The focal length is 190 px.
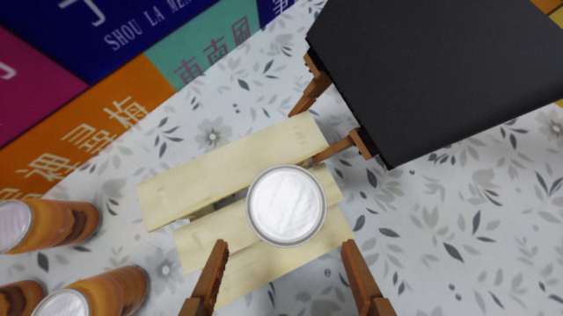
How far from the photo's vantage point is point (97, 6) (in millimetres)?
217

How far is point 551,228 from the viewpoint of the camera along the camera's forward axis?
293 millimetres

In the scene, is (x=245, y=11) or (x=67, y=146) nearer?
(x=67, y=146)

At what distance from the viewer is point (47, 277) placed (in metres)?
0.278

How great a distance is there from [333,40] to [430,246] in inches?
12.92

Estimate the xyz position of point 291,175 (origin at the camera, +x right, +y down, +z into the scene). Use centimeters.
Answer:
(0.8, 1.4, 14.7)

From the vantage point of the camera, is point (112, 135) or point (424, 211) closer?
point (424, 211)

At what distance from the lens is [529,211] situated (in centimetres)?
30.0

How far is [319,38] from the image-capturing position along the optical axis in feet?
0.507

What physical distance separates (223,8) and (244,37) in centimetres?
7.6

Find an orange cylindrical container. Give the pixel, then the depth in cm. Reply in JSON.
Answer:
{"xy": [69, 226], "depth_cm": 25.3}

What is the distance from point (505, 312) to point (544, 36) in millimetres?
386

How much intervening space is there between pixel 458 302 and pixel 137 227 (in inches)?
19.40

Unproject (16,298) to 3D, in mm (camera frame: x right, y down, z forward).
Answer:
(-345, 182, 242)

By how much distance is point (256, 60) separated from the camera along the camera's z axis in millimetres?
386

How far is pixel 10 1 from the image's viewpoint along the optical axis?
0.573 ft

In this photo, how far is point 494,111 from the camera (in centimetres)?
9.1
